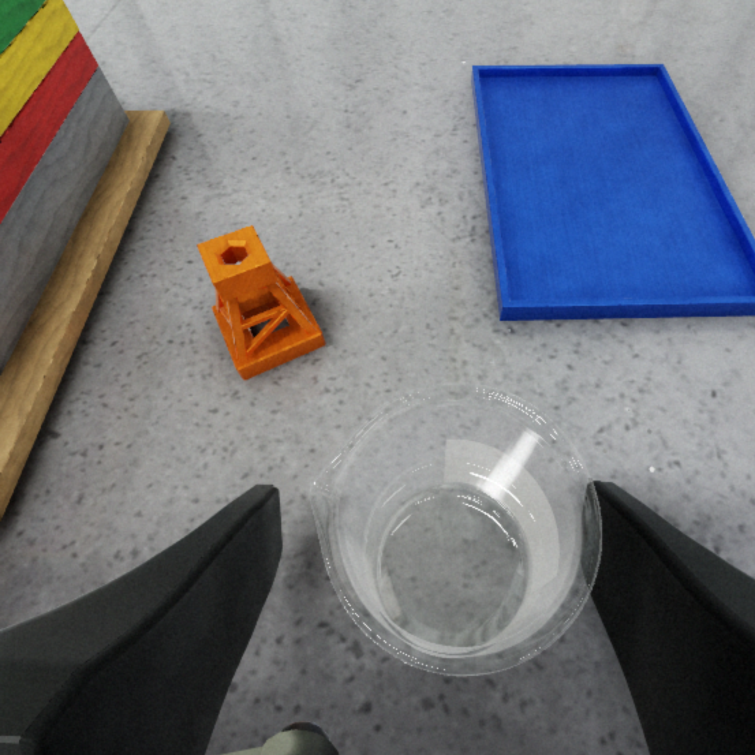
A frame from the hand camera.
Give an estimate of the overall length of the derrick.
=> 45 mm.
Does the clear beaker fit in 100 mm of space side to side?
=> Yes.
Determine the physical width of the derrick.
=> 30 mm.
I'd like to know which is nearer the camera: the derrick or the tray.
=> The derrick.
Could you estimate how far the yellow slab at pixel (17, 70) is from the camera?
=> 166 mm.
